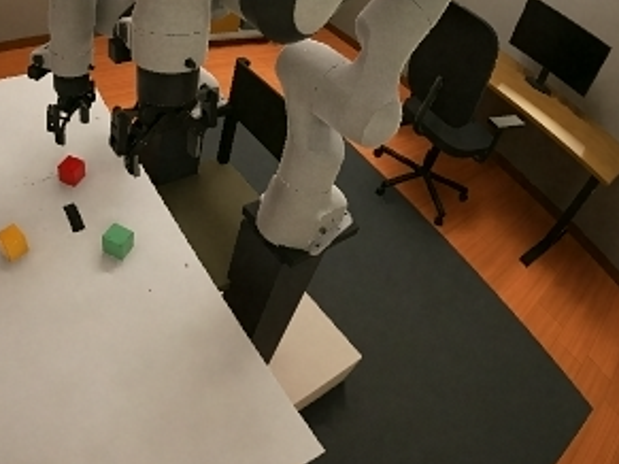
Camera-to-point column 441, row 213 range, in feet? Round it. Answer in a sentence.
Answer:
The distance from the camera to point column 441, row 213 is 8 ft.
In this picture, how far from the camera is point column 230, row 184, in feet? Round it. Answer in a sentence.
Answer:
Point column 230, row 184 lies at roughly 4 ft from the camera.
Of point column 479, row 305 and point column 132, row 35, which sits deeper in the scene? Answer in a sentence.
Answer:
Looking at point column 479, row 305 and point column 132, row 35, the one further back is point column 479, row 305.
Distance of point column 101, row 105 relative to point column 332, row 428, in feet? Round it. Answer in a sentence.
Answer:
distance from point column 332, row 428 to point column 101, row 105 is roughly 4 ft
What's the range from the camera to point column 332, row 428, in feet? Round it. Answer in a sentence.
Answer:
From the viewpoint of this photo, point column 332, row 428 is 5 ft away.
